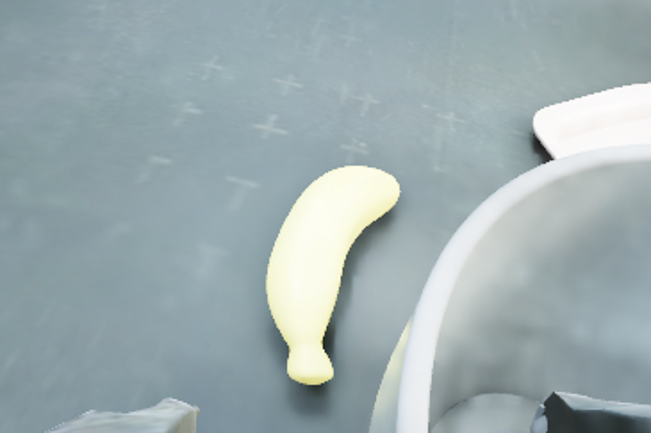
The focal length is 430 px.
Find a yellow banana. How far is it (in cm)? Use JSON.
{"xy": [295, 264], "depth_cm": 15.4}
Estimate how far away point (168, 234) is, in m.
0.197
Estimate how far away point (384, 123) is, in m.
0.242
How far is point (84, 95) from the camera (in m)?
0.255
